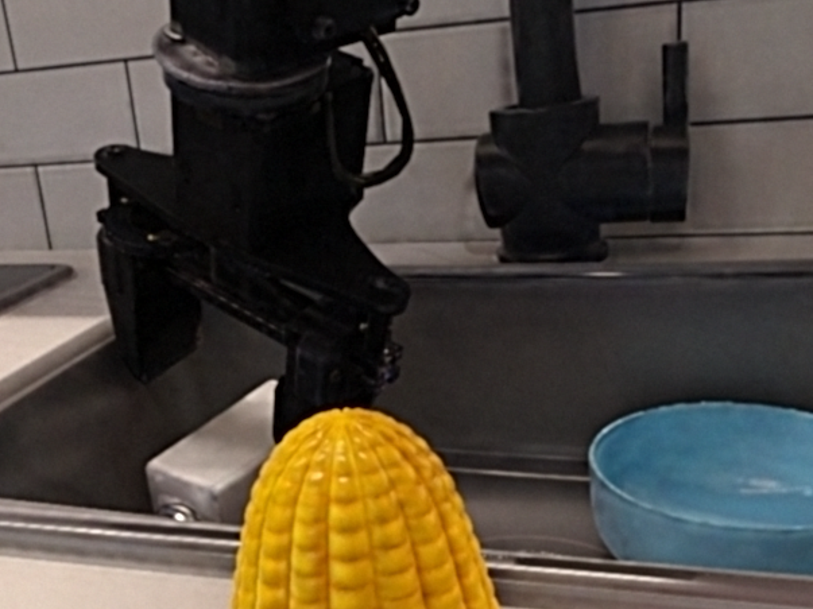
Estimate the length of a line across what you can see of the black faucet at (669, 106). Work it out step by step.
Actual size ~ 5.5 cm
Edge pixels: (669, 41), (669, 221)
Size in pixels = 221 - 41 = 180 px
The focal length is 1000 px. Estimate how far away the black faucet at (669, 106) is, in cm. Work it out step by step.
Distance = focal length * actual size / size in pixels = 1000 * 5.5 / 180 = 30.6 cm
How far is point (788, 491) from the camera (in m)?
0.289
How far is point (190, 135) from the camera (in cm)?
23.5
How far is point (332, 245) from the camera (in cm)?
24.9
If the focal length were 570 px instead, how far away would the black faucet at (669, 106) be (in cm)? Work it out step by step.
Distance = focal length * actual size / size in pixels = 570 * 5.5 / 180 = 17.4 cm
